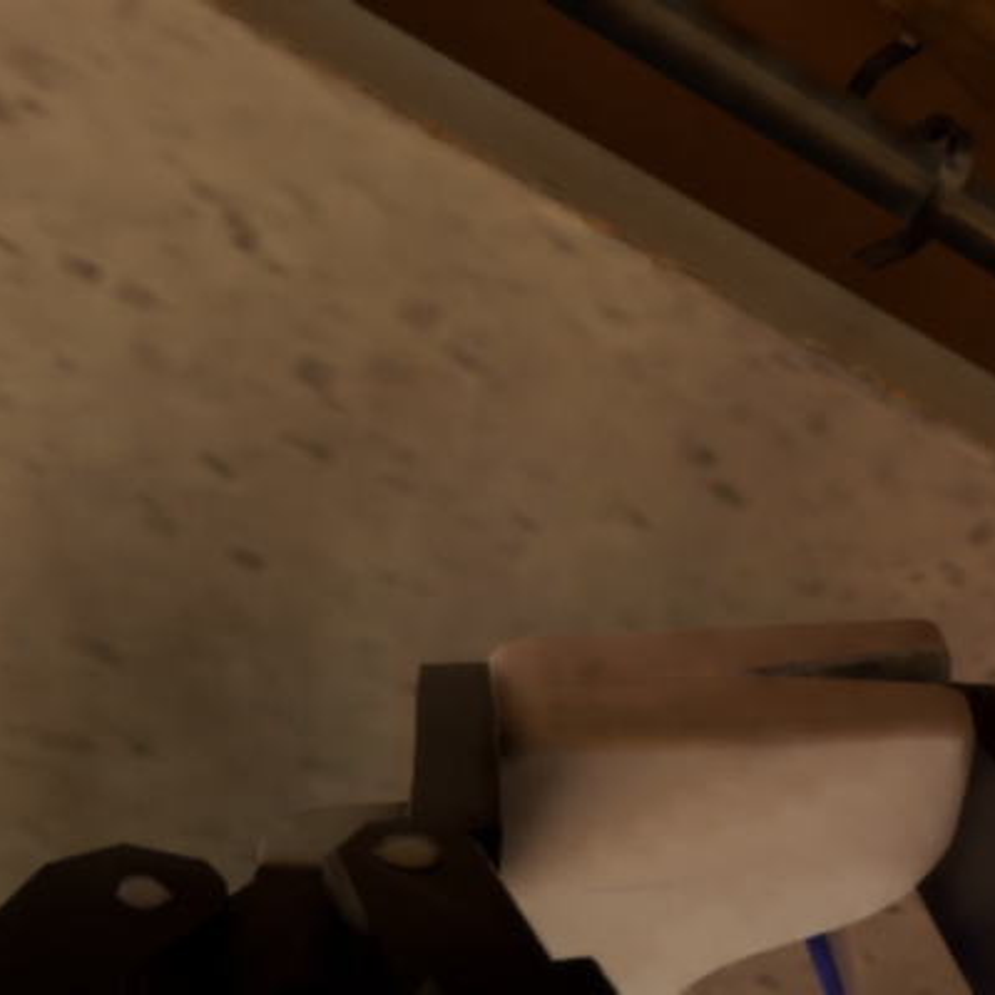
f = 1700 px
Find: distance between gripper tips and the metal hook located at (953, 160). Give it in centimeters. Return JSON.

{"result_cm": 14.2}

